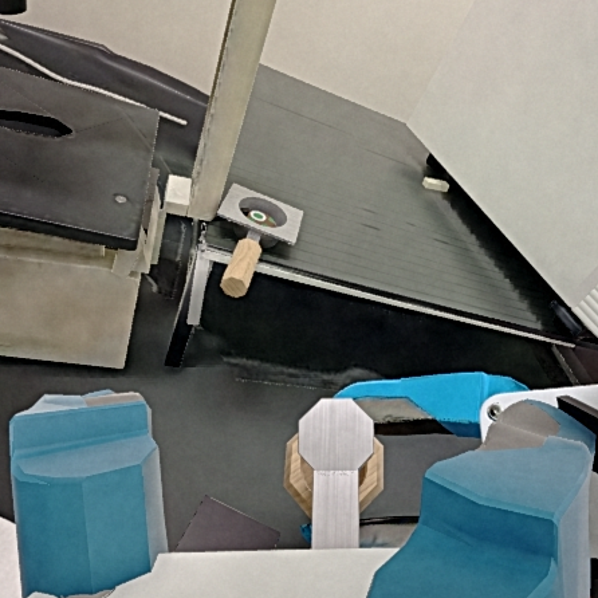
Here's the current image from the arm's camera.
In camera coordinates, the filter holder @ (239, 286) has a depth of 0.327 m.
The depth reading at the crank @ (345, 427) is 0.147 m.
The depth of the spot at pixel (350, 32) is 1.050 m.
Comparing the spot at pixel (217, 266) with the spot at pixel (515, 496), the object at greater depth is the spot at pixel (217, 266).
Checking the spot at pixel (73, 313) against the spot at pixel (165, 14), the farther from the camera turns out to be the spot at pixel (165, 14).
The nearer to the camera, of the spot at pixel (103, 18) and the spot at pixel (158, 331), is the spot at pixel (158, 331).
